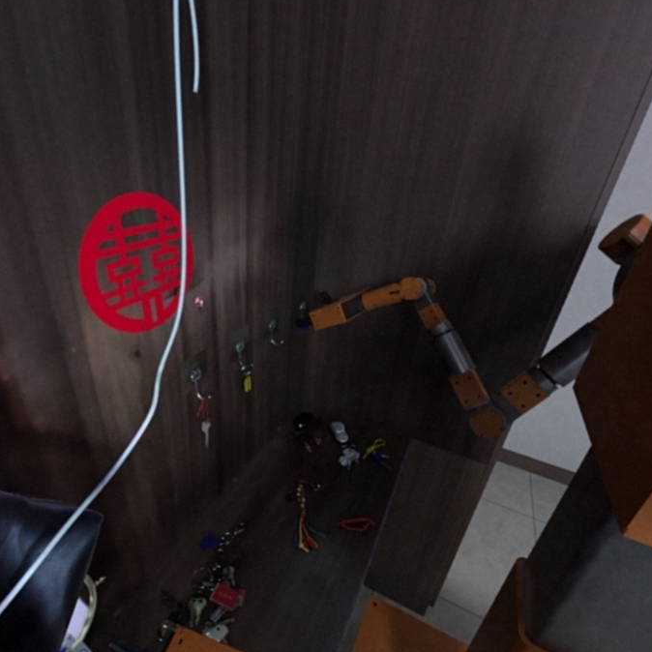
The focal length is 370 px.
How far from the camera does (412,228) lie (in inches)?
34.38

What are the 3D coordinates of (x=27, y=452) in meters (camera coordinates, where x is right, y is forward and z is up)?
(-0.328, 0.380, -0.139)

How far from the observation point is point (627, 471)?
339mm

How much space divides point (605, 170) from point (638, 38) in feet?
0.633

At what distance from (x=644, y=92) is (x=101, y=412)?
3.234 ft

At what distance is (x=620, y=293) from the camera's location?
480 mm

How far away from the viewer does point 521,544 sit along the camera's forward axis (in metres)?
1.642

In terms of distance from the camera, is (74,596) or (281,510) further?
(281,510)

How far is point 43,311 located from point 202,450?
429 mm

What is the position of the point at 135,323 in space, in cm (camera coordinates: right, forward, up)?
(-25.5, 47.8, 0.2)

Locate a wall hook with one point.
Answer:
(190, 380)

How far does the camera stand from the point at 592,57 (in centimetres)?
66.8

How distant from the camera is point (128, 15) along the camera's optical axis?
0.382 m

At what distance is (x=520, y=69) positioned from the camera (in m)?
0.709

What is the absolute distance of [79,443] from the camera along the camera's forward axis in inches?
17.27

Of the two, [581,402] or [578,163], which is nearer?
[581,402]

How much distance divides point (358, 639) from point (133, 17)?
1.379 metres

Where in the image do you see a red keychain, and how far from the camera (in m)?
(226,597), 0.604 m

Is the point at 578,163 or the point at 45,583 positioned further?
the point at 578,163
